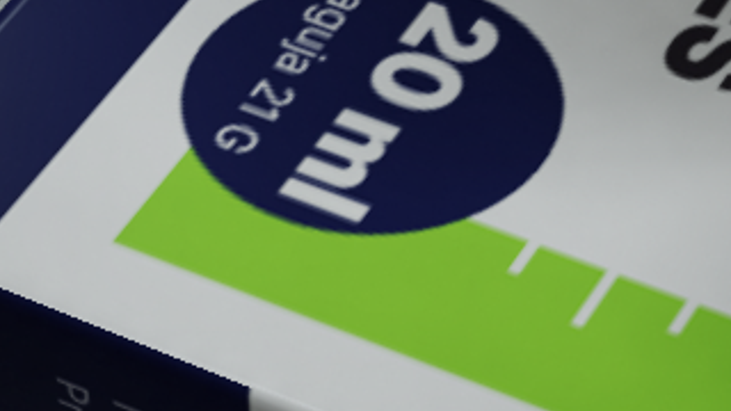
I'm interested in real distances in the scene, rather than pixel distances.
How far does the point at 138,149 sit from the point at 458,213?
42mm

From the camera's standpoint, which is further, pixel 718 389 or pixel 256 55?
pixel 256 55

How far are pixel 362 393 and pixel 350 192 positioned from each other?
34 mm

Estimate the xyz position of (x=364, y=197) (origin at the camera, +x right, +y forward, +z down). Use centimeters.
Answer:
(0.0, 49.8, -0.1)

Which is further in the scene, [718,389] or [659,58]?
[659,58]

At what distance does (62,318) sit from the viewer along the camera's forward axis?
484mm

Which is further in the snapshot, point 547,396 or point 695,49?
point 695,49

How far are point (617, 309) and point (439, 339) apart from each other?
0.073 ft

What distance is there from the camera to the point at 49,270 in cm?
48.9

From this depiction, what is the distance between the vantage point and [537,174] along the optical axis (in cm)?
50.1

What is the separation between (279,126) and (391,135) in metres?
0.01

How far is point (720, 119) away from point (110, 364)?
85 mm

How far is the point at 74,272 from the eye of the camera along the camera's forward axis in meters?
0.49

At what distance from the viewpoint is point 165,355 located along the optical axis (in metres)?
0.48

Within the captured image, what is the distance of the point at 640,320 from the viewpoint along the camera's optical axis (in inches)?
18.99

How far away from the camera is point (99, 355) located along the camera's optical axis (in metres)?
0.48

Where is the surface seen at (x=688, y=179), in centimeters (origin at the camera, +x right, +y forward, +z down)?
(4.1, 50.0, -0.3)

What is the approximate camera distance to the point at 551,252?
491mm

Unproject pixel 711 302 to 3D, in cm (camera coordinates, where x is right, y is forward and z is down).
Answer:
(4.2, 48.5, 1.2)

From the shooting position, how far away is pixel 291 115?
20.02 inches
